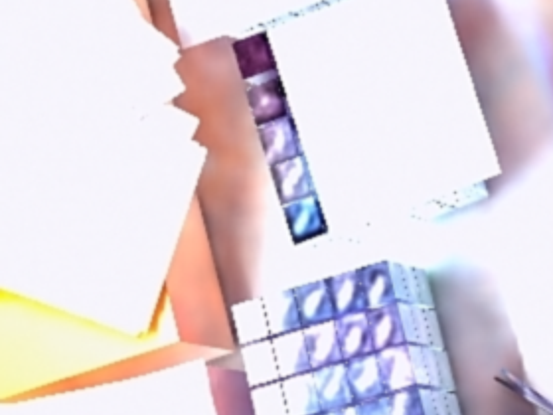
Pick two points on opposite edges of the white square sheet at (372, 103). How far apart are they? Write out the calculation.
True size ≈ 19.8 cm
Opposite edges: (297, 128), (467, 73)
Apparent size = √((467 - 297)² + (128 - 73)²) = 179 px
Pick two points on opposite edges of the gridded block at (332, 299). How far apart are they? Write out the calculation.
True size ≈ 22.2 cm
Opposite edges: (233, 320), (428, 279)
Apparent size = √((428 - 233)² + (320 - 279)²) = 199 px
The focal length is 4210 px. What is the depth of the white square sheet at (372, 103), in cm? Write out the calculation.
Distance = focal length × true size / apparent size = 4210 × 19.8 / 179 = 465.7 cm
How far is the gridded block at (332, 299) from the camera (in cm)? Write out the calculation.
Distance = focal length × true size / apparent size = 4210 × 22.2 / 199 = 469.7 cm
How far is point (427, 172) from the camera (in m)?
4.496
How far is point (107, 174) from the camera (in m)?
4.481
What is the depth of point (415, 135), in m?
4.505
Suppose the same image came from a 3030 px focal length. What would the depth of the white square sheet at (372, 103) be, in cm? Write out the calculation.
Distance = focal length × true size / apparent size = 3030 × 19.8 / 179 = 335.2 cm
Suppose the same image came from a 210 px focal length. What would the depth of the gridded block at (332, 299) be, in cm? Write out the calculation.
Distance = focal length × true size / apparent size = 210 × 22.2 / 199 = 23.4 cm
